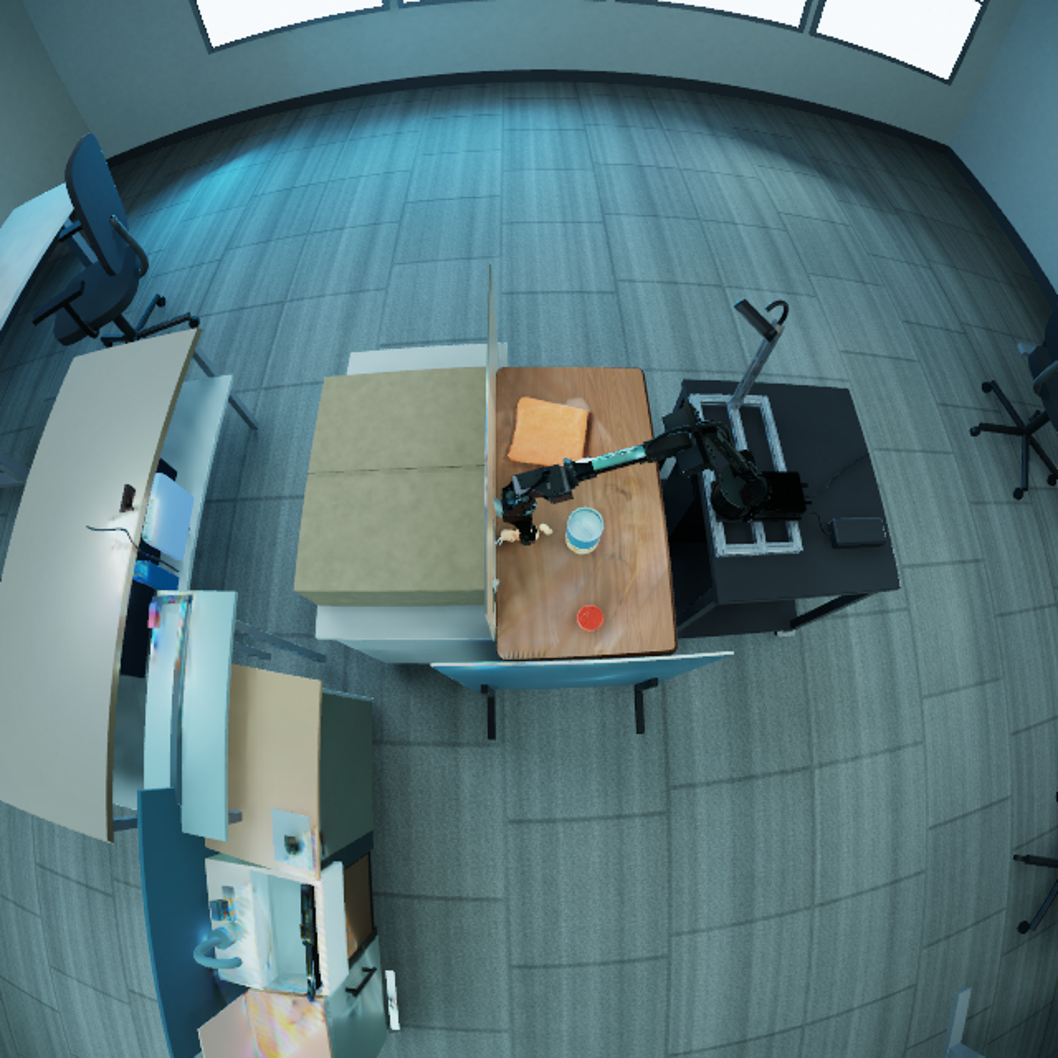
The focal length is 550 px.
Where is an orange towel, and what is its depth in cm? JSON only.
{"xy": [536, 432], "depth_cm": 112.4}
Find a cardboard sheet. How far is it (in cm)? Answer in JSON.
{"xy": [493, 589], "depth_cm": 98.0}
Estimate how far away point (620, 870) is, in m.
1.420
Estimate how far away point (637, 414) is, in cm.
114.8
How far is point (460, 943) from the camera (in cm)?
133.6
